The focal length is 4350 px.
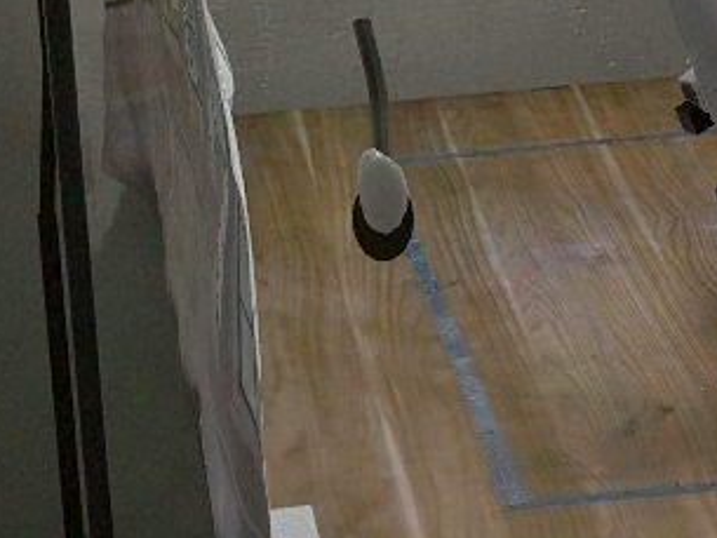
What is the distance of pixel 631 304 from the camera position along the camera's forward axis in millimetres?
4609

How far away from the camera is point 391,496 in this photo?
4.163 metres

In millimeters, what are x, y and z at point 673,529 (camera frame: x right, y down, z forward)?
(293, 243, 4052)

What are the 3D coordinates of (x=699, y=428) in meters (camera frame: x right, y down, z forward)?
(0.335, 0.157, 4.277)

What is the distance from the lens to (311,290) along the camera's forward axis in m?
4.705

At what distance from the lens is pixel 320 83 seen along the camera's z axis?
5292 millimetres

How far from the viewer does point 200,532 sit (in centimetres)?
547.0

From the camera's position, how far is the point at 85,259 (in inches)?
154.34

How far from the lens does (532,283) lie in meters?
4.686

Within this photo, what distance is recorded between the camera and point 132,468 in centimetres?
543.3

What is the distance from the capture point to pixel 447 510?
13.529 ft

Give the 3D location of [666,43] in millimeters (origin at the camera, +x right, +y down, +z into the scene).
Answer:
(377, -276, 5319)
